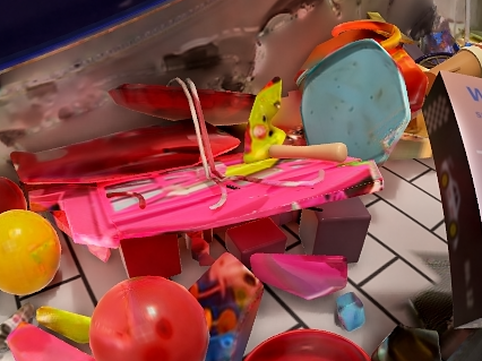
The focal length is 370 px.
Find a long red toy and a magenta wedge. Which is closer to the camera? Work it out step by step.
Long red toy: at (54, 164), depth ≈ 31.7 cm
Magenta wedge: at (289, 273), depth ≈ 23.9 cm
Comparison: 23.9 < 31.7
Answer: magenta wedge
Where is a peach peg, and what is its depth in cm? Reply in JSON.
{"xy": [309, 153], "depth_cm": 27.0}
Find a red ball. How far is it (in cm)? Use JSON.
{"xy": [163, 331], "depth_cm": 17.1}
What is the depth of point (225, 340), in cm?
21.5
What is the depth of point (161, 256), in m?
0.263
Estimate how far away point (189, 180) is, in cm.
28.8
